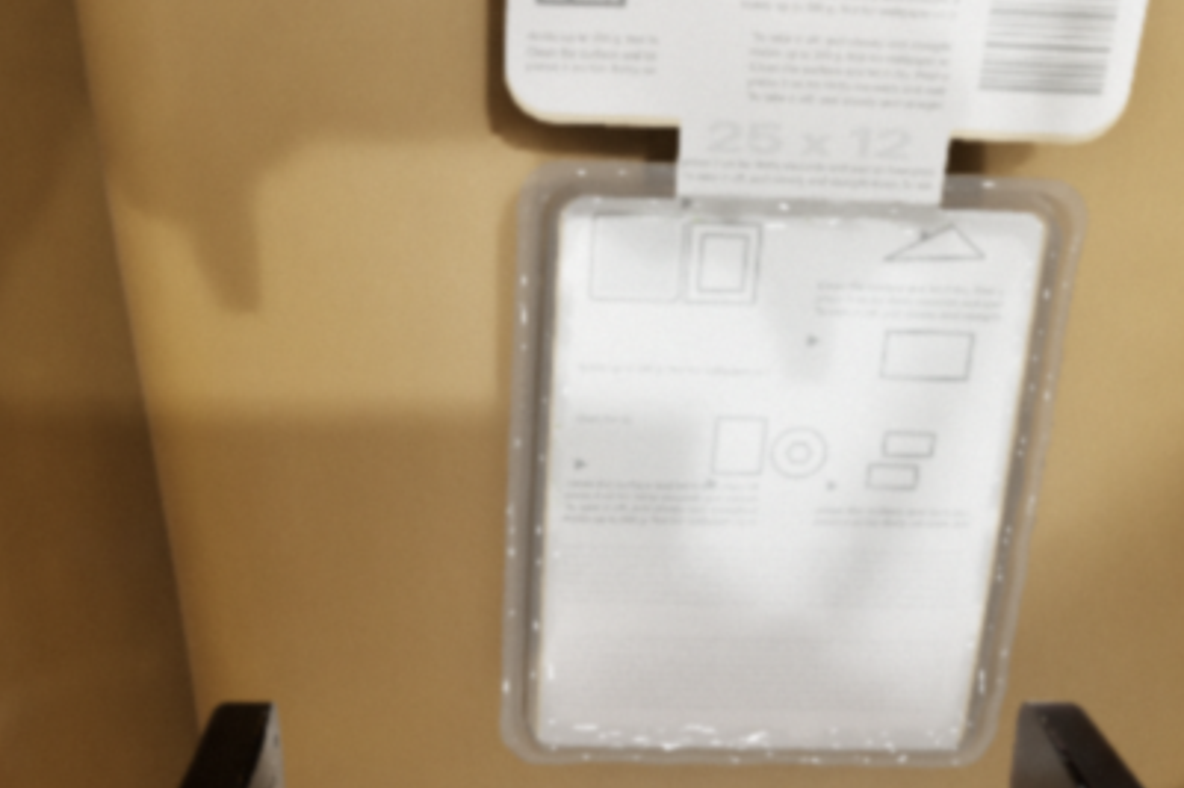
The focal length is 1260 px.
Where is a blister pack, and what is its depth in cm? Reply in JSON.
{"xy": [786, 441], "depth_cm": 22.0}
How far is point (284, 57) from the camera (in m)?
0.216
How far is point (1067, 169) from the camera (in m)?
0.229
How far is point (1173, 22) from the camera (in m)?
0.223
